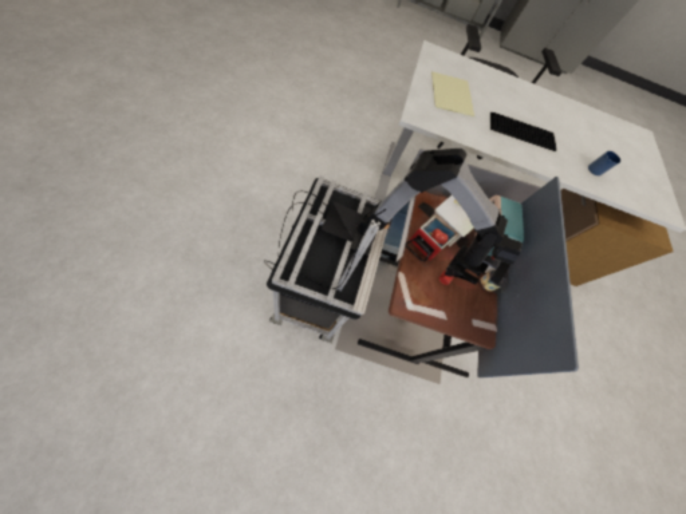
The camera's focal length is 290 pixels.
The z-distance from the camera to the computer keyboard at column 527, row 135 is 56.2 inches.
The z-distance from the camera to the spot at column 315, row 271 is 40.0 inches.
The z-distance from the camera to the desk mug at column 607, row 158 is 53.3 inches.
